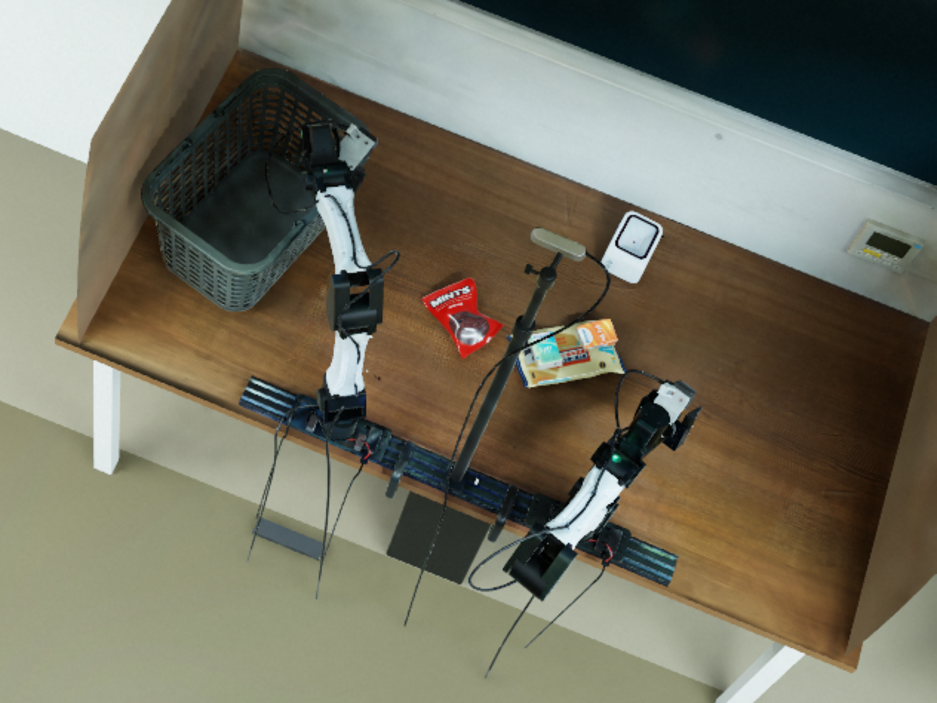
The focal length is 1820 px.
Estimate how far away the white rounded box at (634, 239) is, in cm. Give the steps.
Actual span ≈ 13.9 cm
Edges: (616, 277), (646, 218)
Span in the image = √((646 - 616)² + (277 - 218)²) = 66 px
Depth = focal length × actual span / span in the image = 1820 × 13.9 / 66 = 383.3 cm
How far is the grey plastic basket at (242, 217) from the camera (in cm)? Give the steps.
Actual span ≈ 46.8 cm
Edges: (172, 272), (329, 99)
Span in the image = √((329 - 172)² + (272 - 99)²) = 234 px
Depth = focal length × actual span / span in the image = 1820 × 46.8 / 234 = 364.0 cm
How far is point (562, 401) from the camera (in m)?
3.670
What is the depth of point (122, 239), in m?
3.624
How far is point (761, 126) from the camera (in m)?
3.619
